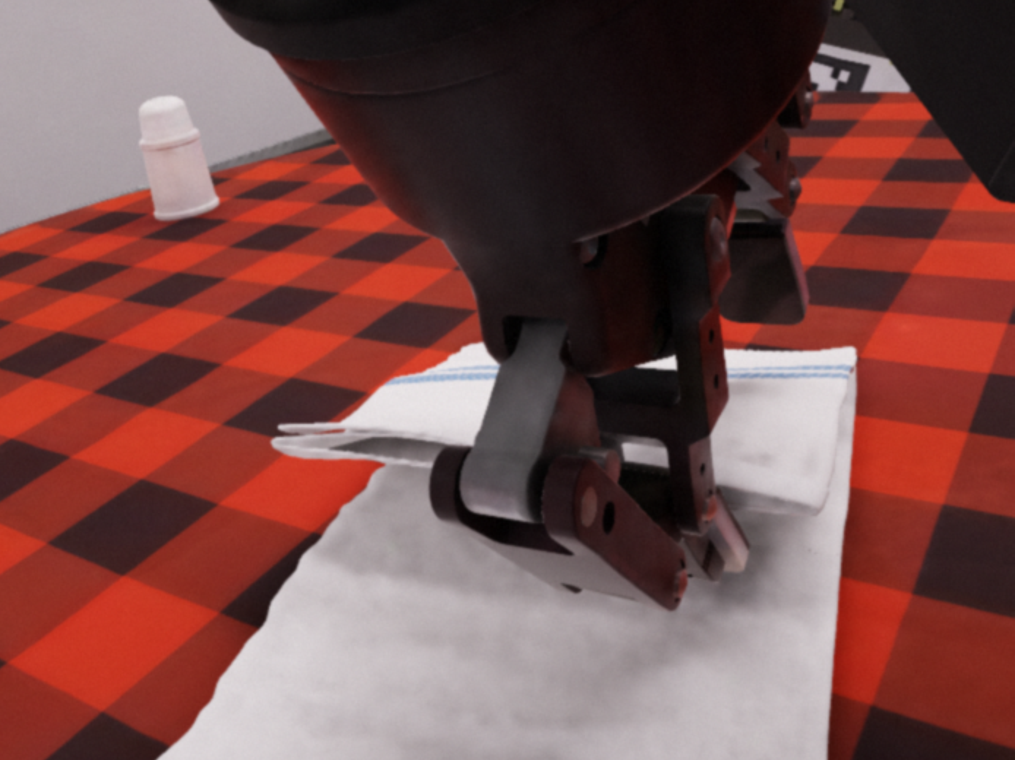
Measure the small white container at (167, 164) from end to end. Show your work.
Real size ≈ 7.5 cm
Edge pixels: (159, 98), (189, 217)
Apparent size = √((189 − 159)² + (217 − 98)²) = 123 px
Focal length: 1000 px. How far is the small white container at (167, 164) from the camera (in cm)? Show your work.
Distance from the camera = focal length × real size / apparent size = 1000 × 7.5 / 123 = 61.0 cm
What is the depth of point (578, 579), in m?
0.175
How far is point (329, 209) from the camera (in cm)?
62.0
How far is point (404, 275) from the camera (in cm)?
49.3
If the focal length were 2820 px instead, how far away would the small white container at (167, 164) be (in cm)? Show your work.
Distance from the camera = focal length × real size / apparent size = 2820 × 7.5 / 123 = 172.0 cm
